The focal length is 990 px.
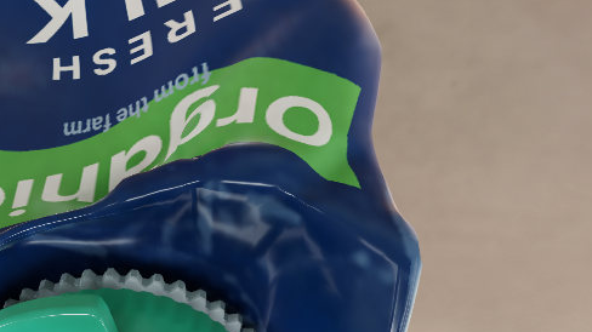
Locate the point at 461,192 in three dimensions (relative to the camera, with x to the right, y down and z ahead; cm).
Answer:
(7.8, 1.3, 48.6)

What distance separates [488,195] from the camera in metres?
0.488

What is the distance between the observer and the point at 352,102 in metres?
0.103

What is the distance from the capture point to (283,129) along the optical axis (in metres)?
0.097

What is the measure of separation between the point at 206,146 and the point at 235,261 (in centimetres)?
1.2

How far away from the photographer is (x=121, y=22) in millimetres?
129

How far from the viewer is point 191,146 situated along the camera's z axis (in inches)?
4.01

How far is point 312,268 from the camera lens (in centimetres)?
9.5

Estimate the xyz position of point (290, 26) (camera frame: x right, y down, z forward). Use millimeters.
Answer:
(-1, -16, 111)

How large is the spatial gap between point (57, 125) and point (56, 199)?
1.5cm

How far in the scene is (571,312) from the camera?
21.32 inches

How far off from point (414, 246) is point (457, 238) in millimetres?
420

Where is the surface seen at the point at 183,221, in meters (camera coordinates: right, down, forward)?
(-0.011, 0.005, 0.096)

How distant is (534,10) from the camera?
16.91 inches

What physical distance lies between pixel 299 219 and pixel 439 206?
403mm

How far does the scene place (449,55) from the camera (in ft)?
1.441

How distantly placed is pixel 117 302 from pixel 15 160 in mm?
23
